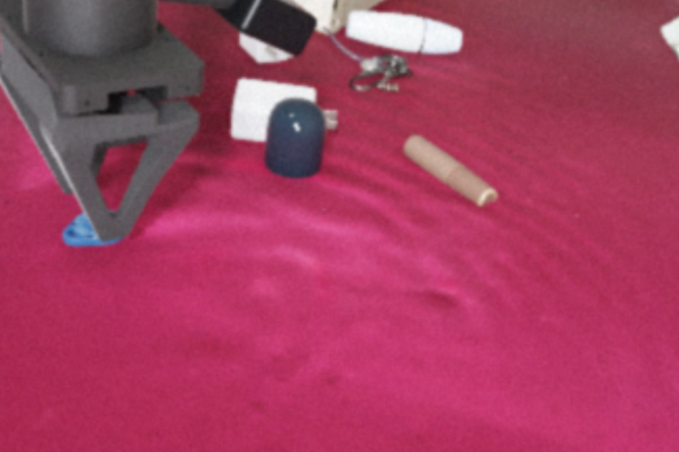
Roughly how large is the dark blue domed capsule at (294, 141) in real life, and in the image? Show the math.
Real size: about 4.8 cm
Edge pixels: (290, 178), (299, 97)
Size in the image = sqrt((299 - 290)^2 + (178 - 97)^2) = 81 px
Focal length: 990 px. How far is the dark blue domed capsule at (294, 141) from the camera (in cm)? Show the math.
Distance = focal length * real size / size in the image = 990 * 4.8 / 81 = 58.7 cm
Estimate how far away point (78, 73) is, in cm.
41.2
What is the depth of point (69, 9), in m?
0.416
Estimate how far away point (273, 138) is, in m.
0.581
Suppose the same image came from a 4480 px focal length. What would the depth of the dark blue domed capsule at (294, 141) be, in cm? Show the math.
Distance = focal length * real size / size in the image = 4480 * 4.8 / 81 = 265.5 cm
